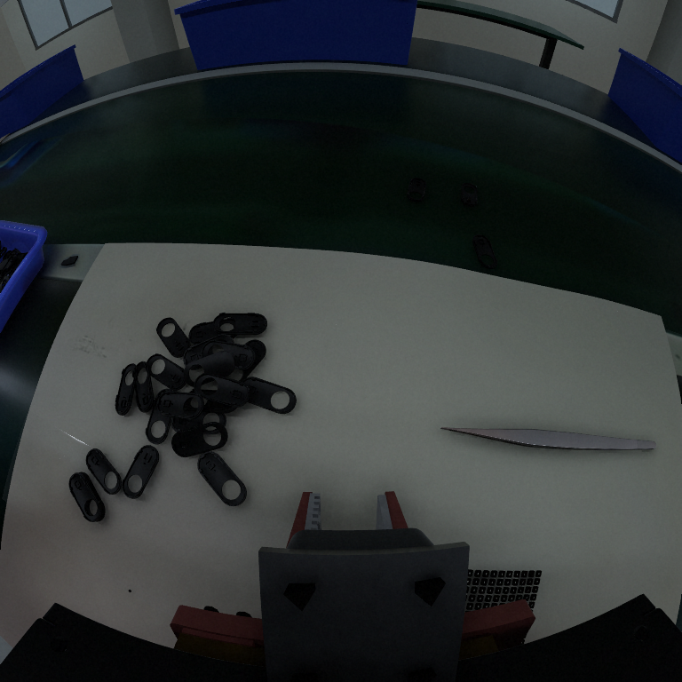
- Is it more than 0.25 m from the camera to the upturned black shell at (226, 360)?
- no
- hey which is further back, the steel tweezers at (523, 435) or the spot at pixel (125, 308)
Tell me briefly.
- Looks like the spot at pixel (125, 308).
- what depth is the loose black shell at (96, 455) at
(Unit: meters) Tell me briefly.
- Around 0.154 m.
- depth from camera for the spot at pixel (71, 329)
(Unit: meters) Tell me briefly.
- About 0.196 m.
- how far away is the spot at pixel (485, 546) from the camera in this shot
(Unit: meters) Tell me briefly.
- 0.136 m.
- Depth to the spot at pixel (284, 91), please. (Unit: meters) Answer in a sentence.
- It's 0.372 m away.
- Check: the spot at pixel (371, 31) nearer than 0.8 m to camera?
- yes
